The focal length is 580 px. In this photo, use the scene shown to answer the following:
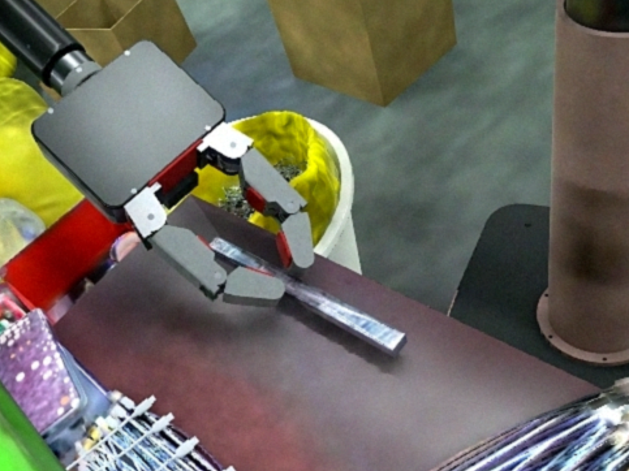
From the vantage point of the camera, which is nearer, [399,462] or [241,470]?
[399,462]

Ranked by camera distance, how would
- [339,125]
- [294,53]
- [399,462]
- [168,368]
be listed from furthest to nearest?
[294,53], [339,125], [168,368], [399,462]

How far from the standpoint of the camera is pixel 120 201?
48.8cm

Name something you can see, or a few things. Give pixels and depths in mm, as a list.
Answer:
- grey metal bar (229, 255): 566 mm

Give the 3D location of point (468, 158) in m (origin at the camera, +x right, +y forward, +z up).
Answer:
(0.443, 1.749, 0.222)

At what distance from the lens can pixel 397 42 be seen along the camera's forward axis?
1.93 meters

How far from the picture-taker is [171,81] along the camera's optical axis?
53.6 cm

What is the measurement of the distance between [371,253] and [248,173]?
111.3 centimetres

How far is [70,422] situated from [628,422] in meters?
0.46

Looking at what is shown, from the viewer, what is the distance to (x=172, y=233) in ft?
1.61

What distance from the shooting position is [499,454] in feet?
1.31

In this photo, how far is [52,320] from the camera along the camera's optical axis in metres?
0.76

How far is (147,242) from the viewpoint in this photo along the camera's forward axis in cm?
51.2

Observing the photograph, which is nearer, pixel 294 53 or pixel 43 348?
pixel 43 348

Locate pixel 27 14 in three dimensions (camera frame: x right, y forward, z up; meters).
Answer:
(-0.262, 0.525, 0.201)

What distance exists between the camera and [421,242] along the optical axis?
5.199 feet

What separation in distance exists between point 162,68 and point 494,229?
0.88m

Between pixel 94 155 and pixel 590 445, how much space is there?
0.44 metres
